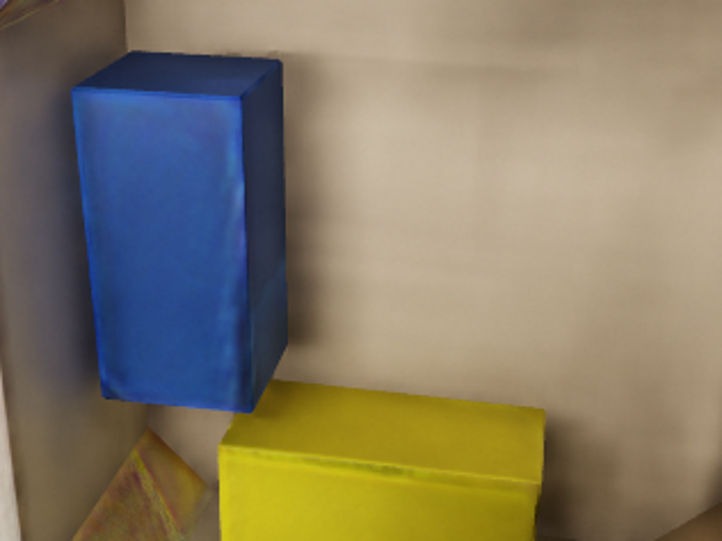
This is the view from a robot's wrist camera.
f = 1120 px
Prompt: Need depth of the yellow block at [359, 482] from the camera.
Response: Its depth is about 20.4 centimeters.

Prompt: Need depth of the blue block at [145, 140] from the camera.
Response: Its depth is about 18.4 centimeters.

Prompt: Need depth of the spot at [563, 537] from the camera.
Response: Its depth is about 23.3 centimeters.

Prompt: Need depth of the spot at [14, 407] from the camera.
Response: Its depth is about 17.8 centimeters.

